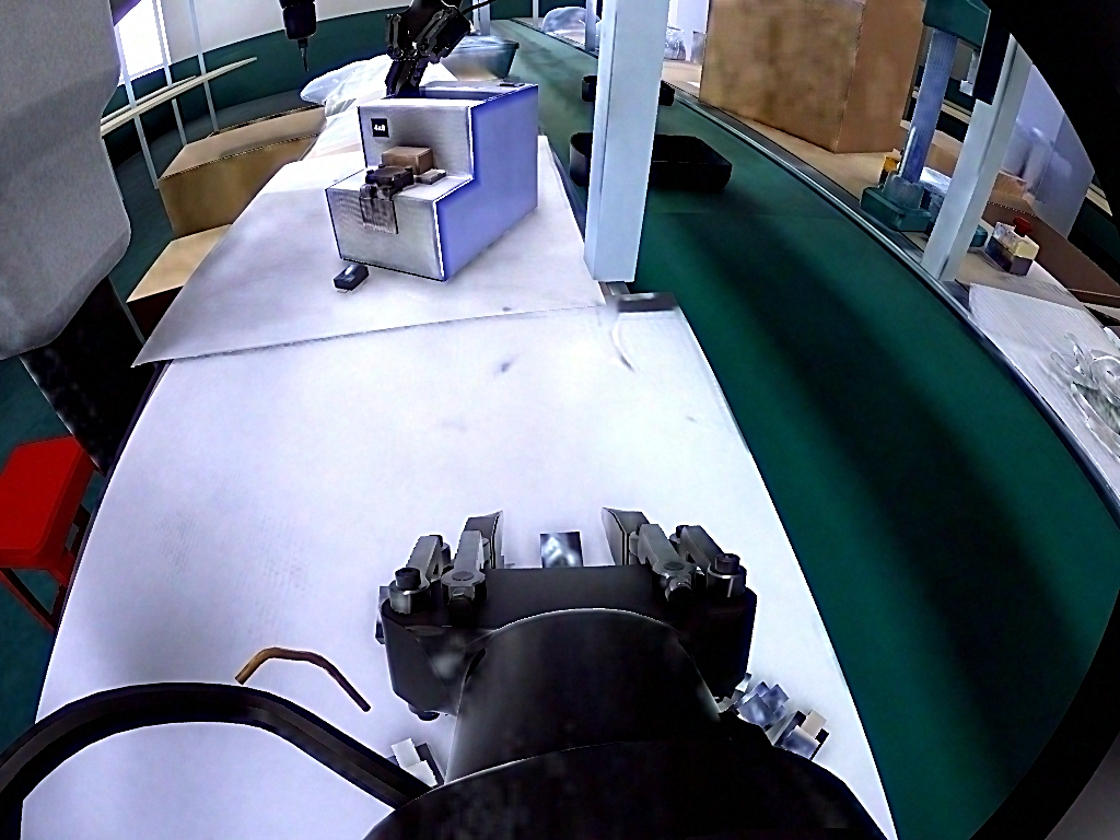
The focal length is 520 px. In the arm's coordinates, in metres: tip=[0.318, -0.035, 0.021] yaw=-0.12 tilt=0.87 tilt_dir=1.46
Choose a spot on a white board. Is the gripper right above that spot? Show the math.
White board: pixel (234, 292)
Where the gripper would land: (552, 542)
Gap right in the picture: about -0.292 m
Gap up in the picture: about 0.260 m
Picture right, in the arm's axes = (cos(yaw), sin(yaw)) = (cos(-0.12), sin(-0.12)) = (0.993, -0.120)
Picture up, in the arm's axes = (-sin(yaw), cos(yaw)) = (0.120, 0.993)
Move = gap right * picture right + gap up * picture up = -0.292 * (0.993, -0.120) + 0.260 * (0.120, 0.993) = (-0.259, 0.293) m
Target = tip + move = (0.318, -0.035) + (-0.259, 0.293) = (0.059, 0.258) m
Length of the move = sqrt((-0.259)^2 + 0.293^2) = 0.391 m
Lined up (within 0.02 m)? 0.391 >= 0.02, so no
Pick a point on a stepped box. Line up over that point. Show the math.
Stepped box: pixel (448, 205)
Where the gripper would land: (552, 542)
Gap right in the picture: about -0.070 m
Gap up in the picture: about 0.256 m
Picture right, in the arm's axes = (cos(yaw), sin(yaw)) = (cos(-0.12), sin(-0.12)) = (0.993, -0.120)
Picture up, in the arm's axes = (-sin(yaw), cos(yaw)) = (0.120, 0.993)
Move = gap right * picture right + gap up * picture up = -0.070 * (0.993, -0.120) + 0.256 * (0.120, 0.993) = (-0.039, 0.263) m
Target = tip + move = (0.318, -0.035) + (-0.039, 0.263) = (0.279, 0.228) m
Length of the move = sqrt((-0.039)^2 + 0.263^2) = 0.266 m
Lined up before moving (within 0.02 m)? 0.266 >= 0.02, so no
